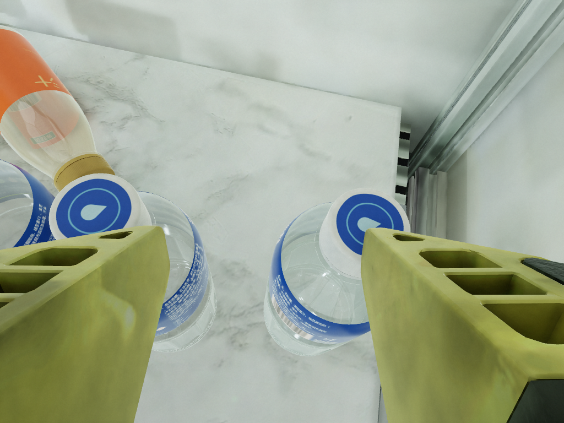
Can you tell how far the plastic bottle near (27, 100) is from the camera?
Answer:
29.0 cm
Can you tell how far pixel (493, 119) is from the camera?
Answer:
34.0 cm
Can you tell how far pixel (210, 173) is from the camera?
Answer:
34.4 cm
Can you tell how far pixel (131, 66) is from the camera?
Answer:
38.2 cm
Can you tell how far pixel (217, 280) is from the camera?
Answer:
30.8 cm
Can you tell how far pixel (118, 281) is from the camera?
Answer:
7.3 cm
